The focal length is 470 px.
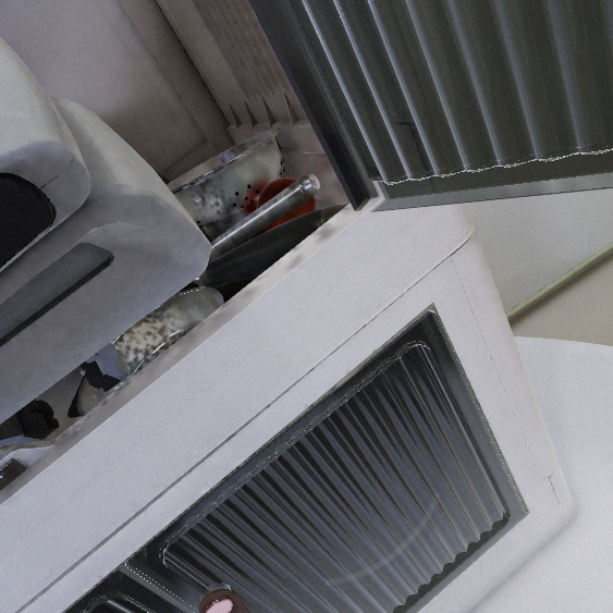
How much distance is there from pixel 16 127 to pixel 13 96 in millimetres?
11

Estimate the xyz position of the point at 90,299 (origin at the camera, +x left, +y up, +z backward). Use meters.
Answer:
(0.076, 0.002, -0.159)

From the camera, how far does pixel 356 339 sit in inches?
8.87

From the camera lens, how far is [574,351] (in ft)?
1.609

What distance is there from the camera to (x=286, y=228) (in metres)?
0.238

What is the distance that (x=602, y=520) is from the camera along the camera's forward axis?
0.363 metres

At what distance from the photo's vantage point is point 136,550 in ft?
0.674

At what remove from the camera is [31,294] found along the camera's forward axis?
14.4 cm

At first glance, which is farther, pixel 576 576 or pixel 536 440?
pixel 576 576

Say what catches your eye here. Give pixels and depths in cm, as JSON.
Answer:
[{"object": "turner", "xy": [287, 195], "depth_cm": 24.3}]

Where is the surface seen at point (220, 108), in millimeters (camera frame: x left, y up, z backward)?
(78, 173, -427)

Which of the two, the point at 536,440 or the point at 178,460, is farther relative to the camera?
the point at 536,440

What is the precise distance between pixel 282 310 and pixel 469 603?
11.61 inches

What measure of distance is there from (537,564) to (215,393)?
0.308m

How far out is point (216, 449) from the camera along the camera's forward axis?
0.210m

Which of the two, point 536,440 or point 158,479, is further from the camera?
point 536,440

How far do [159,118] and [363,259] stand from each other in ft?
0.947

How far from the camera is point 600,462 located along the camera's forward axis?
39.7 cm
